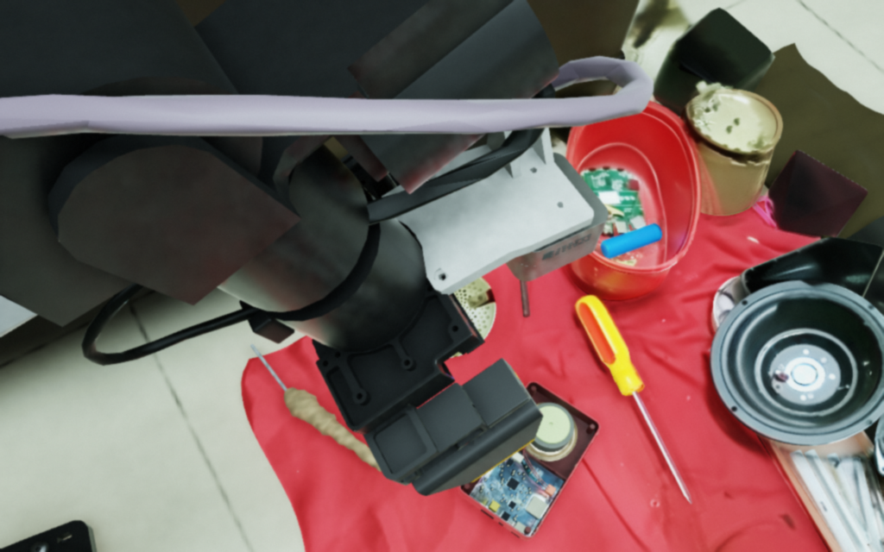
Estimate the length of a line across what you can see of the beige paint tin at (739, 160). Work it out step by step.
Actual span ≈ 11.4 cm
Edge pixels: (721, 88), (751, 206)
Span in pixels = √((751 − 721)² + (206 − 88)²) = 122 px
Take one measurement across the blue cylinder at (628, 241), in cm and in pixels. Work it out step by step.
Actual span ≈ 5.8 cm
Edge pixels: (601, 251), (661, 230)
Span in pixels = √((661 − 601)² + (251 − 230)²) = 64 px
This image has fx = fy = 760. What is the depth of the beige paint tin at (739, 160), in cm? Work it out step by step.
Depth = focal length × actual span ÷ span in pixels = 760 × 11.4 ÷ 122 = 71.0 cm
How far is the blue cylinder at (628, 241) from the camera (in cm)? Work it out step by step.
Depth = focal length × actual span ÷ span in pixels = 760 × 5.8 ÷ 64 = 68.9 cm
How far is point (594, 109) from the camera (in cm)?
14.1
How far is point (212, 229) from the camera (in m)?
0.170
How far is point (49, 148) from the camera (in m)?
0.136
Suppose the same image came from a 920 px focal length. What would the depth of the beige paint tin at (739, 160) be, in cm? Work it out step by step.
Depth = focal length × actual span ÷ span in pixels = 920 × 11.4 ÷ 122 = 86.0 cm
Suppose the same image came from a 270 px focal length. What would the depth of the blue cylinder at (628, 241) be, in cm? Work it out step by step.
Depth = focal length × actual span ÷ span in pixels = 270 × 5.8 ÷ 64 = 24.5 cm
